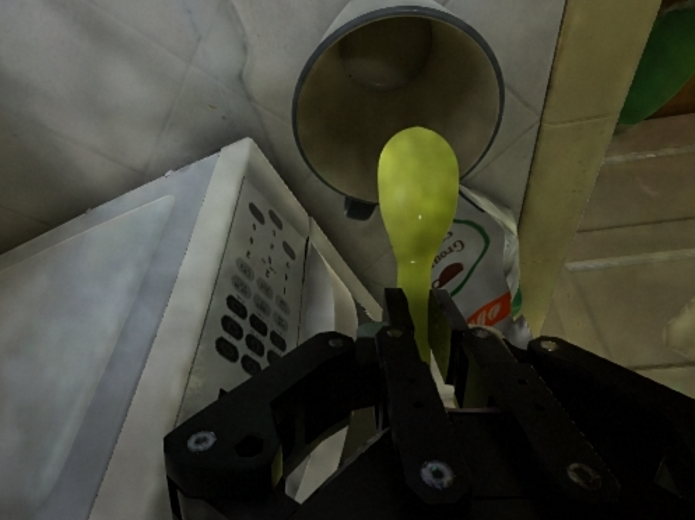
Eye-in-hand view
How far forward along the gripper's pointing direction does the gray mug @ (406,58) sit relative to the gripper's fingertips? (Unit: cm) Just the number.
13.1
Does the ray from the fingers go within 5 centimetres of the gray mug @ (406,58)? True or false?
False.
